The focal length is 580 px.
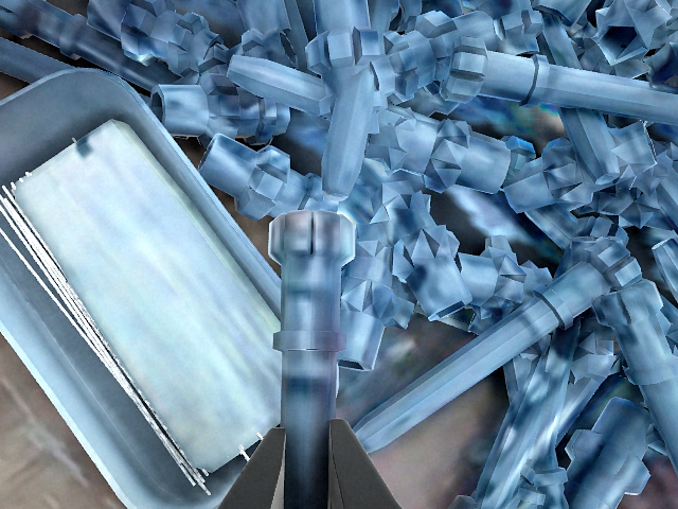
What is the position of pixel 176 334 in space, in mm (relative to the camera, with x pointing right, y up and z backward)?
(-46, -23, -164)

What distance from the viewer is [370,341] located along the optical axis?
159 mm

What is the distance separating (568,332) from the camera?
0.570 feet

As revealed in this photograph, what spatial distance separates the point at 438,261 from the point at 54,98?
11.9cm

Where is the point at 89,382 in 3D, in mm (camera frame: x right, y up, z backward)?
(-74, -38, -169)

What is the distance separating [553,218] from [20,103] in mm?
163

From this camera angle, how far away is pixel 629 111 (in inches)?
6.56

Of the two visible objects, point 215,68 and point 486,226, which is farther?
point 486,226

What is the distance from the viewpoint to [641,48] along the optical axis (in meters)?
0.16

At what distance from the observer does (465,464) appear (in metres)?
0.18

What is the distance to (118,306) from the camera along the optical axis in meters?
0.16

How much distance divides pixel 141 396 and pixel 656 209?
16.8cm

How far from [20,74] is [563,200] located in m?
0.18

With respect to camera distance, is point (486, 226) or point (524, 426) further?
point (486, 226)

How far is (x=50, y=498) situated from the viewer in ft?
0.54

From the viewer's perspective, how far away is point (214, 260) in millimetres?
170

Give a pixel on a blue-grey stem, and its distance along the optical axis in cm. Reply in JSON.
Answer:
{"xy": [303, 306], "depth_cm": 11.1}
